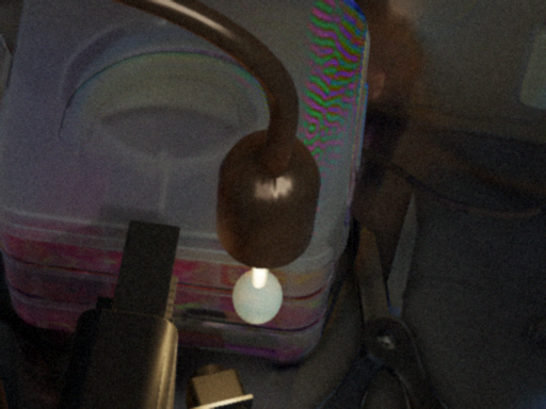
[request] farther from camera: the black handled scissors at [373, 352] or the copper desk lamp at [279, 193]?
[reply] black handled scissors
[request] How far does the black handled scissors at [373, 352] sit from pixel [79, 395] (centimetres)? Digits only.
[reply] 27
[request] What's the distance from my viewpoint to pixel [25, 408] (centimetres)? Digits only.
[reply] 98
